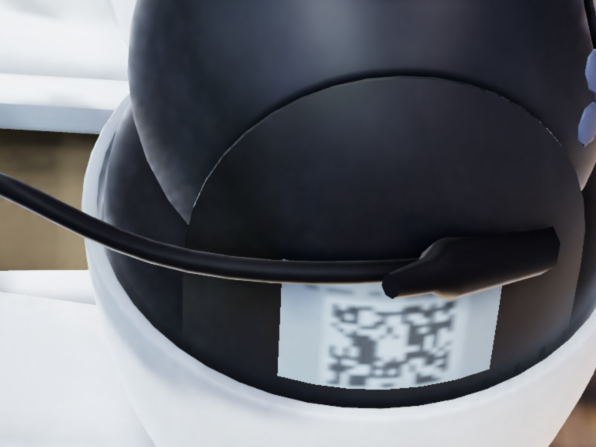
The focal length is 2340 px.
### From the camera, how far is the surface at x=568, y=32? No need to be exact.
40 cm.

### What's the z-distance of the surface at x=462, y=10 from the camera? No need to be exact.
39 cm.

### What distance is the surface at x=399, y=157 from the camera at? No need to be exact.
39 cm.

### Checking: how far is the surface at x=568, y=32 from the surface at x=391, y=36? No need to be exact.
3 cm.

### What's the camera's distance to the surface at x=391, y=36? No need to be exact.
39 cm.

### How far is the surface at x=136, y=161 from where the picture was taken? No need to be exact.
44 cm.

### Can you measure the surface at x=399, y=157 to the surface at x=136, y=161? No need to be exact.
7 cm.

